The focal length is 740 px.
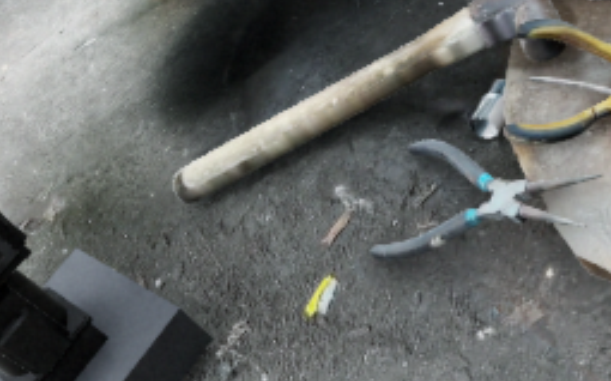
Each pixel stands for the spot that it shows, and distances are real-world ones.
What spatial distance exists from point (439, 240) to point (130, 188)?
12.62 inches

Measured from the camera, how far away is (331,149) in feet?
1.820

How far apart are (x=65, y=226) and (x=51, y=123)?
6.35 inches

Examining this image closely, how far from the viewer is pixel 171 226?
0.603 metres

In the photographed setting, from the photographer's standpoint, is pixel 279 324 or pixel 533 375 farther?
pixel 279 324

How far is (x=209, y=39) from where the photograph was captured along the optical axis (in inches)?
28.71

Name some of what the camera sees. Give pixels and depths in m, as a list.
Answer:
- yellow handled pliers (600, 49): 0.419 m

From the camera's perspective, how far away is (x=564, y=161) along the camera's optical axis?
41.1cm

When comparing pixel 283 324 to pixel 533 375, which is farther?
pixel 283 324

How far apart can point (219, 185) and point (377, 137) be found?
13.0cm

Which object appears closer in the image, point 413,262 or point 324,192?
point 413,262

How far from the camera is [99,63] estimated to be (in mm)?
812

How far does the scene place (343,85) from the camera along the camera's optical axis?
0.533 m

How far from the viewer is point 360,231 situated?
503 millimetres

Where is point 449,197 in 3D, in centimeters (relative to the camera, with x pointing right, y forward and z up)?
(9.6, 49.2, -0.5)

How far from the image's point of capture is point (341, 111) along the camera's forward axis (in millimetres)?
533

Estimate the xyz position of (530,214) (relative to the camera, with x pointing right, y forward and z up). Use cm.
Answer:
(12.0, 39.0, -1.3)

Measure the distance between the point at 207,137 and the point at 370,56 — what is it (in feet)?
0.510
